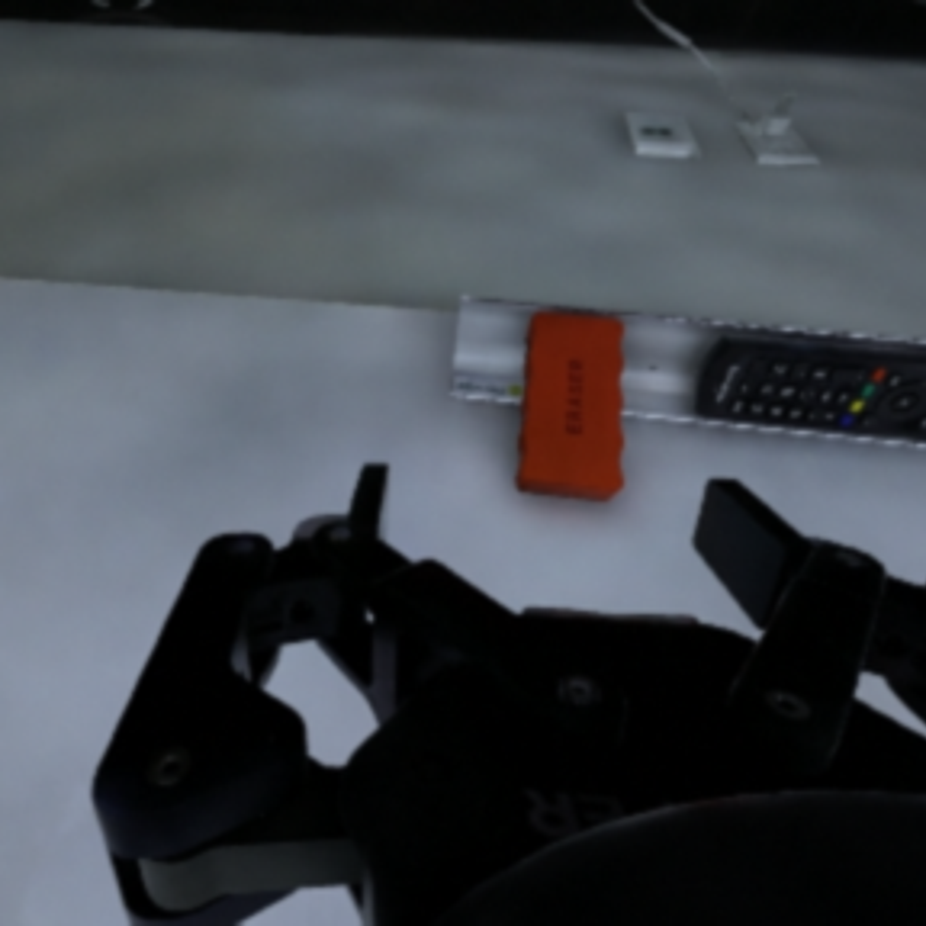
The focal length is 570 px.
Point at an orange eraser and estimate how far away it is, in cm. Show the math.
Pixel: (577, 384)
Edge pixels: (521, 403), (619, 409)
Size in the image = √((619 − 521)² + (409 − 403)²) = 98 px
True size ≈ 5.5 cm
Depth = focal length × true size / size in the image = 570 × 5.5 / 98 = 32.0 cm
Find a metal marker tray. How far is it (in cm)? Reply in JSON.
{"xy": [654, 374], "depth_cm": 38.0}
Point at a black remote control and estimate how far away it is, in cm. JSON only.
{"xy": [911, 384], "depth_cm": 32.8}
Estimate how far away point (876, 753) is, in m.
0.074
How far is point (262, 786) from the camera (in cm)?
6.8
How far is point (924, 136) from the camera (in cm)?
72.6
